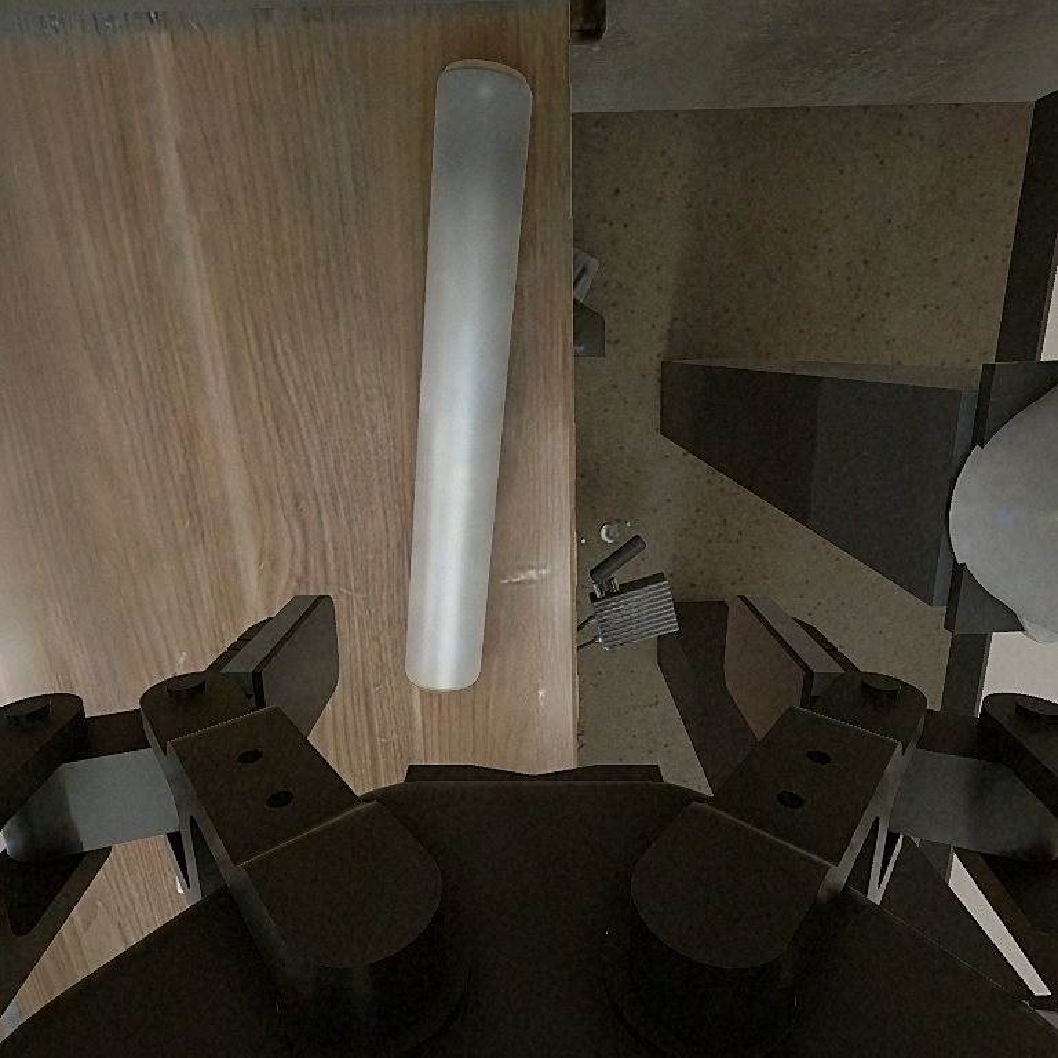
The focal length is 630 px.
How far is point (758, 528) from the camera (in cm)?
130.5
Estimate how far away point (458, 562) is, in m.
0.353
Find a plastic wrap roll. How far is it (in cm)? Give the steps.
Pixel: (485, 177)
Edges: (450, 692), (486, 60)
Size in the image = sqrt((486 - 450)^2 + (692 - 60)^2) = 633 px
True size ≈ 32.3 cm
Depth = focal length * true size / size in the image = 630 * 32.3 / 633 = 32.1 cm
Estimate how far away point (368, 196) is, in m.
0.344
